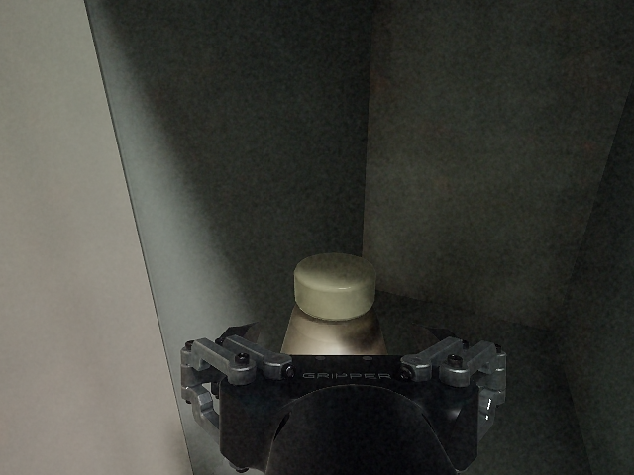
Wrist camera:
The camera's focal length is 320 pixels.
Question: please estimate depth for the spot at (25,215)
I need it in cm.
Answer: 13.6 cm

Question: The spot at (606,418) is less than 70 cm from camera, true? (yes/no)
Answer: yes

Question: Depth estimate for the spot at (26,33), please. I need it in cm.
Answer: 13.4 cm

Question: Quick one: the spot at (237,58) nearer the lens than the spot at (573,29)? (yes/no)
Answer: yes

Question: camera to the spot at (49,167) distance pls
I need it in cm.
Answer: 14.6 cm

